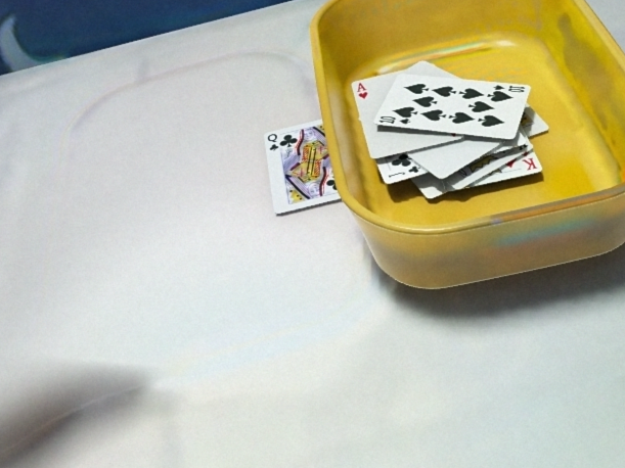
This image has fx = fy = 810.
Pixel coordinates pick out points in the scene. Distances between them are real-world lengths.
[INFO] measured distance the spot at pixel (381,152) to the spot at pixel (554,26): 6in.
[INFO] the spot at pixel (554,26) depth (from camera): 21in.
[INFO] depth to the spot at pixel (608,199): 14in.
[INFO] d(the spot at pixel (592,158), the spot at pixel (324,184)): 6in.
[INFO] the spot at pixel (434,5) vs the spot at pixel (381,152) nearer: The spot at pixel (381,152).
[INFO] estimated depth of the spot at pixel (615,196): 14in.
